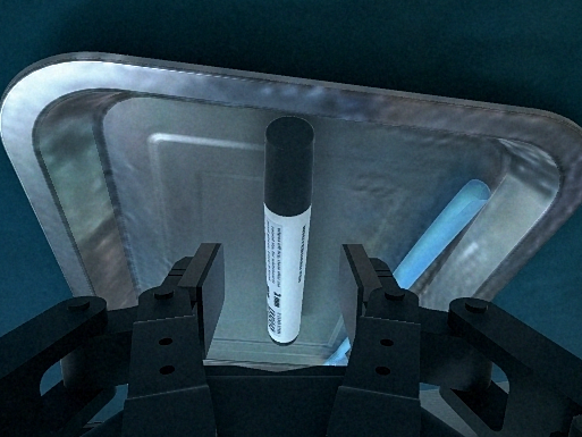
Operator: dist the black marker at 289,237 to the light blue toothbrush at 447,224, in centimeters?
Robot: 6.1 centimeters
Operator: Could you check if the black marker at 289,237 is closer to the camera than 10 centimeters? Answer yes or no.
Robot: no
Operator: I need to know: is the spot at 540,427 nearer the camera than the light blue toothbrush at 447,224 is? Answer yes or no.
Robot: yes
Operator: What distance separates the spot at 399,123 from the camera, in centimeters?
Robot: 13.2 centimeters
